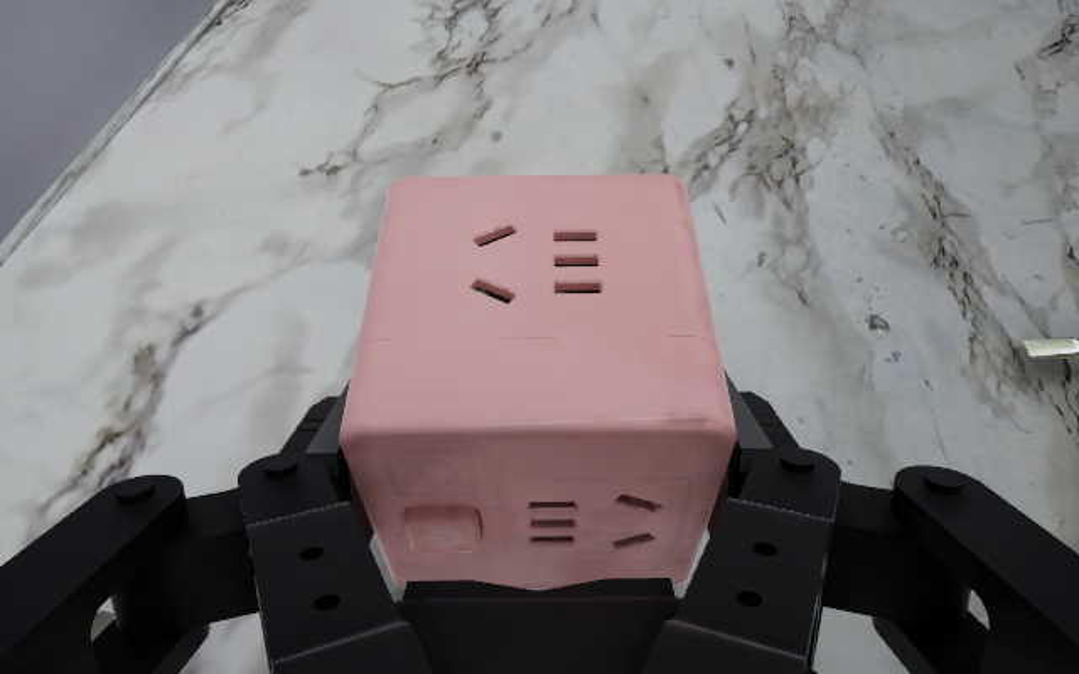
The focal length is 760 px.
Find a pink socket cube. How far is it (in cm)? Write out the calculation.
Position in the image: (488, 408)
Edges: (349, 384), (726, 379)
Size in the image = √((726 - 349)² + (384 - 379)²) = 377 px
True size ≈ 5.7 cm
Distance = focal length · true size / size in the image = 760 · 5.7 / 377 = 11.5 cm
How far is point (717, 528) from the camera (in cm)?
8.6
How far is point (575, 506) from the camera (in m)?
0.126
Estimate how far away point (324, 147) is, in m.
0.285
